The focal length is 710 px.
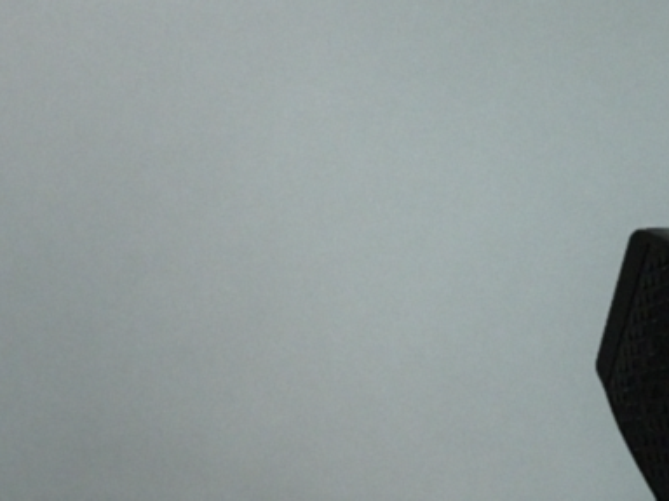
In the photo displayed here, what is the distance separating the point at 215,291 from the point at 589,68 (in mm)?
112

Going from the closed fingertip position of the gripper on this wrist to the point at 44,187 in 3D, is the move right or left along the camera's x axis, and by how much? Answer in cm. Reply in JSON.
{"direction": "left", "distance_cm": 7.9}

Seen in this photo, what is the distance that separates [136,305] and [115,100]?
0.062 meters

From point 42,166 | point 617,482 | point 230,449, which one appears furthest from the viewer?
point 42,166

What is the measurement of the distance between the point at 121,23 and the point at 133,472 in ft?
0.434

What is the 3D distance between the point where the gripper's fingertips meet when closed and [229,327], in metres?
0.106

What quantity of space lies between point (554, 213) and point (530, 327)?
0.029 metres

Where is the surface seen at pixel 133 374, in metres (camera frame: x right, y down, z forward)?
(-0.057, 0.035, 0.197)

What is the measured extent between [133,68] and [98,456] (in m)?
0.114

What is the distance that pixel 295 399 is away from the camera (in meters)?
0.185

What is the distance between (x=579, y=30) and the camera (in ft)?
0.588

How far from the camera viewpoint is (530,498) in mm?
169

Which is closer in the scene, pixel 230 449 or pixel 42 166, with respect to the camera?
pixel 230 449

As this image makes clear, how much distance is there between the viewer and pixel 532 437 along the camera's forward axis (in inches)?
6.71

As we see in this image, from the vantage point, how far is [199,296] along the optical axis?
19.5cm

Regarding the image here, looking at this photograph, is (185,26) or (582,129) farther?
(185,26)

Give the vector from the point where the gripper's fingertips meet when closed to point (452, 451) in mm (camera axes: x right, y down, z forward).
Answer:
(38, 42, 86)

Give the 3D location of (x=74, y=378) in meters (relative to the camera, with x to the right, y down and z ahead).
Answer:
(-0.075, 0.037, 0.201)

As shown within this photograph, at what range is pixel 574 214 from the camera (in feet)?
0.572

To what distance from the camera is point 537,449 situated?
0.170 m

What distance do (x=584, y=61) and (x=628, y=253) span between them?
0.353 ft

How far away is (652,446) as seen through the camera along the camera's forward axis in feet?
0.264

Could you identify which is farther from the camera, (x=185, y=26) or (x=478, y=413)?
(x=185, y=26)

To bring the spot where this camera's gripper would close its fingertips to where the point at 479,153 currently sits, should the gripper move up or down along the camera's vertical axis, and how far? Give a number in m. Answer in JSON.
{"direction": "up", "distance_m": 0.031}

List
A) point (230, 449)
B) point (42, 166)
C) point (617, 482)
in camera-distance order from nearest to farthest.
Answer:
point (617, 482) → point (230, 449) → point (42, 166)

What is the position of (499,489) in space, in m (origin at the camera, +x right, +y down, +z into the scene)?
(0.039, 0.057, 0.171)

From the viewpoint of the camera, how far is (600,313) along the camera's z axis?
170 mm
